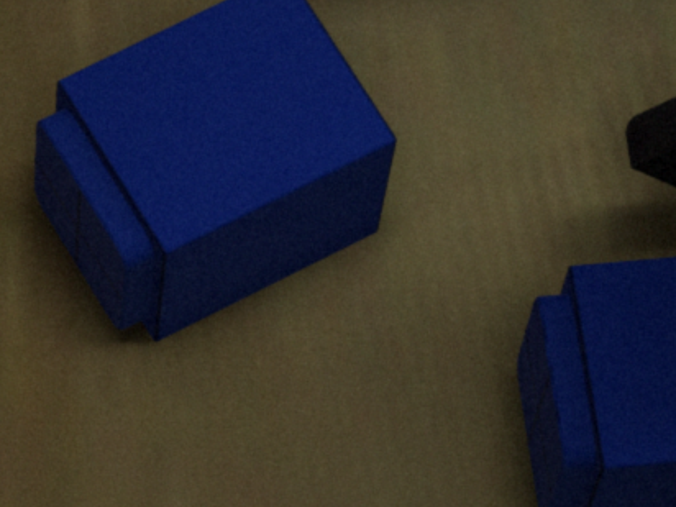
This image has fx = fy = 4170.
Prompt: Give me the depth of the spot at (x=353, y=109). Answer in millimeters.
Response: 600 mm.

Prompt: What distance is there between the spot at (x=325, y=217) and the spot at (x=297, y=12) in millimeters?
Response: 30 mm.

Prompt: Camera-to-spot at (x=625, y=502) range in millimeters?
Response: 593 mm.

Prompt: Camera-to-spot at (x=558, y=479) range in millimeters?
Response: 589 mm.

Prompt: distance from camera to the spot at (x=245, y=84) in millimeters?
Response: 600 mm.

